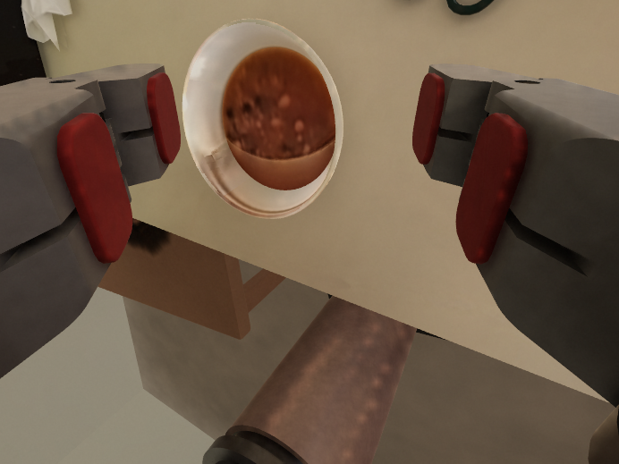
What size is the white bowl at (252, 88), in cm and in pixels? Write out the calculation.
True span ≈ 14.8 cm
Edge pixels: (262, 19), (262, 218)
Span in the image = 218 - 19 = 199 px
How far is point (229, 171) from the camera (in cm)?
30.4
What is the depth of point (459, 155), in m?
0.107
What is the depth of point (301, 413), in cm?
34.1
